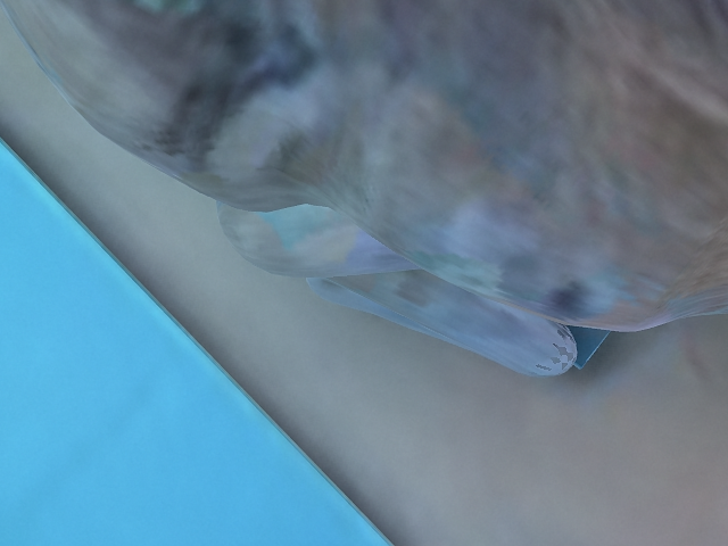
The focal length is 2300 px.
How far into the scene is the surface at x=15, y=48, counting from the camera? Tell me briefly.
Looks like 53 cm.
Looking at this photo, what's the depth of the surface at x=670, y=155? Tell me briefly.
The camera is 41 cm from the surface at x=670, y=155.
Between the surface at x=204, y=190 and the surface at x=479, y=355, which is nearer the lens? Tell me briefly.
The surface at x=204, y=190 is the nearer one.
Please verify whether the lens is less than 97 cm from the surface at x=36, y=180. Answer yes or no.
yes
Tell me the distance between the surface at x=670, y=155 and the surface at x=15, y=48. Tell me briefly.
Estimated: 18 cm.
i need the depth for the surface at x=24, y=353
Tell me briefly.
It's roughly 49 cm from the lens.
